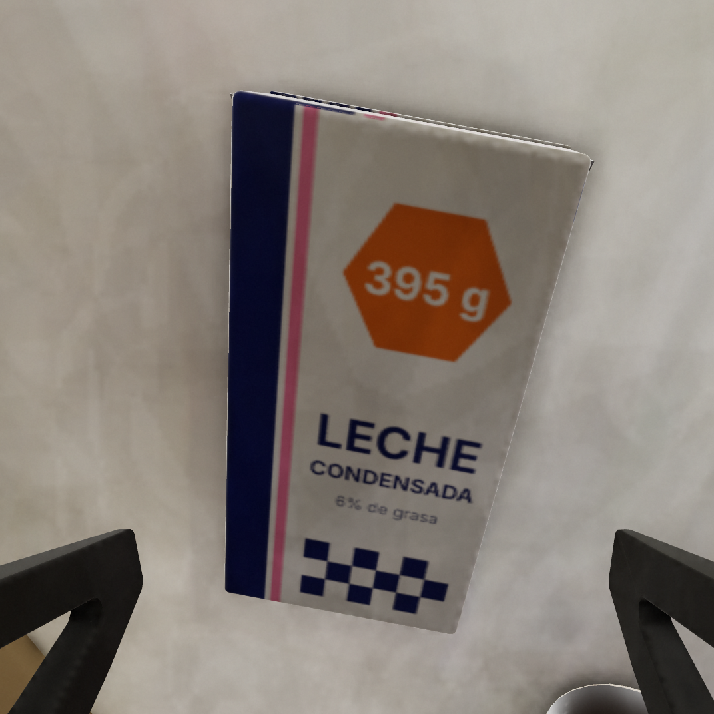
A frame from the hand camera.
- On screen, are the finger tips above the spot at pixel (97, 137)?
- no
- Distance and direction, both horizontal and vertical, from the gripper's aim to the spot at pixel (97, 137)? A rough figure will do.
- left by 7 cm, then up by 8 cm
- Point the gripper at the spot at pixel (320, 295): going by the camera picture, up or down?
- up
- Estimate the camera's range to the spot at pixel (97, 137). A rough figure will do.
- roughly 13 cm
